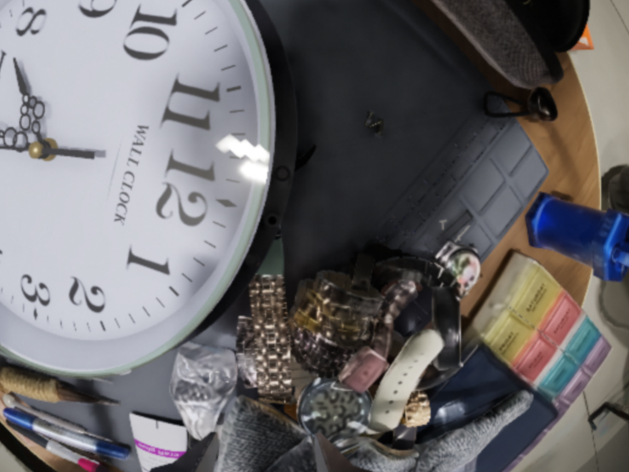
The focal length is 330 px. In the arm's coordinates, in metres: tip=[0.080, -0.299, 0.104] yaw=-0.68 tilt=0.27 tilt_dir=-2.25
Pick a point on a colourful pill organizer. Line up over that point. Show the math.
Colourful pill organizer: pixel (536, 322)
Spot straight below the gripper: (269, 349)
Error right in the picture: about 0.159 m
Error up in the picture: about 0.010 m
Picture right, in the arm's axes = (cos(yaw), sin(yaw)) = (cos(-0.68), sin(-0.68)) = (0.778, -0.629)
Picture up, in the arm's axes = (-sin(yaw), cos(yaw)) = (0.629, 0.778)
Move = error right * picture right + error up * picture up = 0.159 * (0.778, -0.629) + 0.010 * (0.629, 0.778) = (0.130, -0.092) m
Target = tip + move = (0.080, -0.299) + (0.130, -0.092) = (0.210, -0.391) m
Distance to move = sqrt(0.130^2 + (-0.092)^2) = 0.159 m
Lined up before moving (within 0.02 m)? 0.159 >= 0.02, so no
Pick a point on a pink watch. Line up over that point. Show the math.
Pink watch: pixel (381, 345)
Spot straight below the gripper: (269, 349)
Error right in the picture: about 0.055 m
Error up in the picture: about 0.006 m
Picture right, in the arm's axes = (cos(yaw), sin(yaw)) = (cos(-0.68), sin(-0.68)) = (0.778, -0.629)
Picture up, in the arm's axes = (-sin(yaw), cos(yaw)) = (0.629, 0.778)
Move = error right * picture right + error up * picture up = 0.055 * (0.778, -0.629) + 0.006 * (0.629, 0.778) = (0.047, -0.030) m
Target = tip + move = (0.080, -0.299) + (0.047, -0.030) = (0.127, -0.329) m
Distance to move = sqrt(0.047^2 + (-0.030)^2) = 0.056 m
Lined up before moving (within 0.02 m)? 0.056 >= 0.02, so no
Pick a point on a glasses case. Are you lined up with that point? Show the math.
Glasses case: pixel (553, 22)
Spot straight below the gripper: (269, 349)
Error right in the picture: about 0.181 m
Error up in the picture: about 0.203 m
Picture right, in the arm's axes = (cos(yaw), sin(yaw)) = (cos(-0.68), sin(-0.68)) = (0.778, -0.629)
Picture up, in the arm's axes = (-sin(yaw), cos(yaw)) = (0.629, 0.778)
Move = error right * picture right + error up * picture up = 0.181 * (0.778, -0.629) + 0.203 * (0.629, 0.778) = (0.269, 0.044) m
Target = tip + move = (0.080, -0.299) + (0.269, 0.044) = (0.349, -0.255) m
Distance to move = sqrt(0.269^2 + 0.044^2) = 0.273 m
Lined up (within 0.02 m)? 0.273 >= 0.02, so no
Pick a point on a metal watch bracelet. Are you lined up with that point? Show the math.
Metal watch bracelet: pixel (269, 318)
Spot straight below the gripper: (269, 349)
Error right in the picture: about 0.000 m
Error up in the picture: about 0.016 m
Picture right, in the arm's axes = (cos(yaw), sin(yaw)) = (cos(-0.68), sin(-0.68)) = (0.778, -0.629)
Picture up, in the arm's axes = (-sin(yaw), cos(yaw)) = (0.629, 0.778)
Move = error right * picture right + error up * picture up = 0.000 * (0.778, -0.629) + 0.016 * (0.629, 0.778) = (0.010, 0.012) m
Target = tip + move = (0.080, -0.299) + (0.010, 0.012) = (0.090, -0.287) m
Distance to move = sqrt(0.010^2 + 0.012^2) = 0.016 m
Lined up (within 0.02 m)? 0.016 < 0.02, so yes
